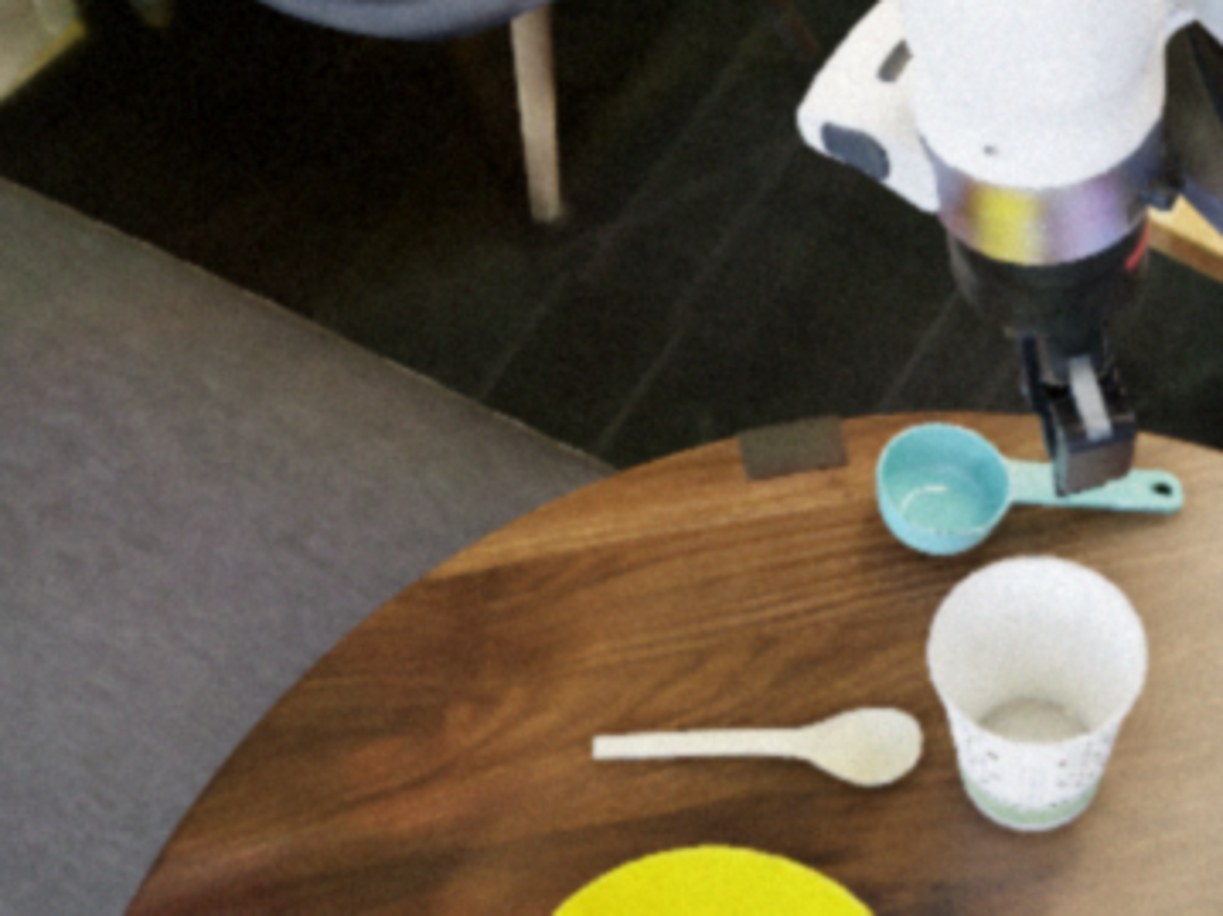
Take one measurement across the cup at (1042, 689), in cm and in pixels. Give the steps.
Real span ~ 8.4 cm
Edges: (951, 718), (1147, 657)
Apparent span = sqrt((1147 - 951)**2 + (718 - 657)**2) = 205 px
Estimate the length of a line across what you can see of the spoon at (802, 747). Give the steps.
Real span ~ 14.6 cm
Edges: (593, 747), (919, 747)
Apparent span = 919 - 593 = 326 px
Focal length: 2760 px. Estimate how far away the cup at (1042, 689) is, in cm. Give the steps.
Depth = focal length * real span / apparent span = 2760 * 8.4 / 205 = 113.1 cm
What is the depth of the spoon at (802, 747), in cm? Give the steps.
Depth = focal length * real span / apparent span = 2760 * 14.6 / 326 = 123.6 cm
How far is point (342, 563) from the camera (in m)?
2.080
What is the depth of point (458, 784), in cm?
123.6
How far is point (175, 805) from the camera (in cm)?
197.4
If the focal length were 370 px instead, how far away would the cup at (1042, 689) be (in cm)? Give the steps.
Depth = focal length * real span / apparent span = 370 * 8.4 / 205 = 15.2 cm
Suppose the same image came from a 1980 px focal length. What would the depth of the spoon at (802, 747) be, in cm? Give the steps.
Depth = focal length * real span / apparent span = 1980 * 14.6 / 326 = 88.7 cm
